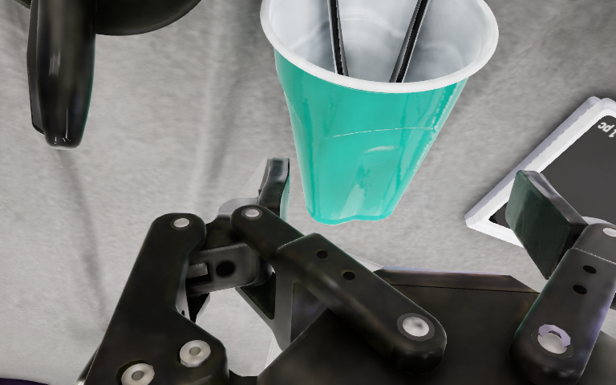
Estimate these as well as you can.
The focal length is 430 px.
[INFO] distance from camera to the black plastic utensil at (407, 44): 21.3cm
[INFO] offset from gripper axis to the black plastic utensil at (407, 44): right by 1.2cm and up by 3.9cm
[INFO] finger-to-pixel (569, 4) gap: 13.8cm
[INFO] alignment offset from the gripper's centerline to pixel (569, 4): right by 9.5cm and up by 5.5cm
